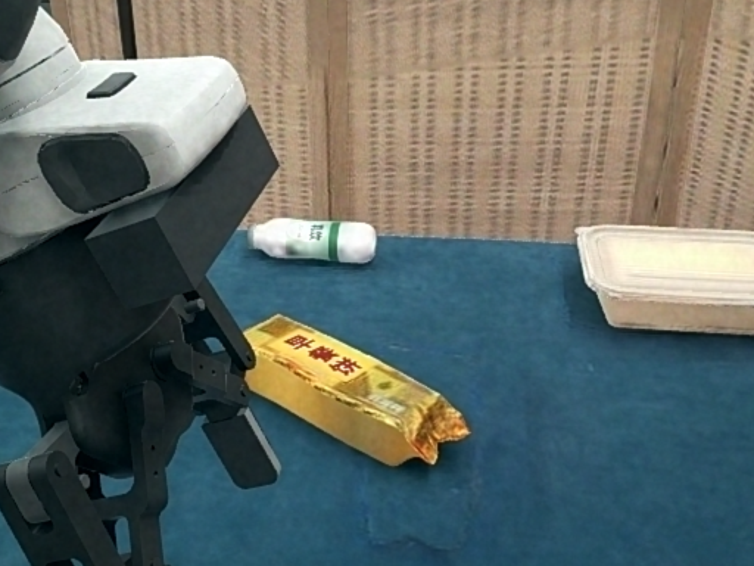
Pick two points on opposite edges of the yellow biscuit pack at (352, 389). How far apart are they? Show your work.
Physical size ≈ 6.7 cm
Endpoints: (329, 433), (370, 356)
Size in the image = √((370 - 329)² + (433 - 356)²) = 87 px
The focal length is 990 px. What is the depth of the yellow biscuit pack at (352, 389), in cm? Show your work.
Depth = focal length × physical size / size in the image = 990 × 6.7 / 87 = 76.2 cm
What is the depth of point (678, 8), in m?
1.217
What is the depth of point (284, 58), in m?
1.544
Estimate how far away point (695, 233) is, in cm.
91.6
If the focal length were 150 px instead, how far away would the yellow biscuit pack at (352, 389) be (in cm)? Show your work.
Depth = focal length × physical size / size in the image = 150 × 6.7 / 87 = 11.6 cm
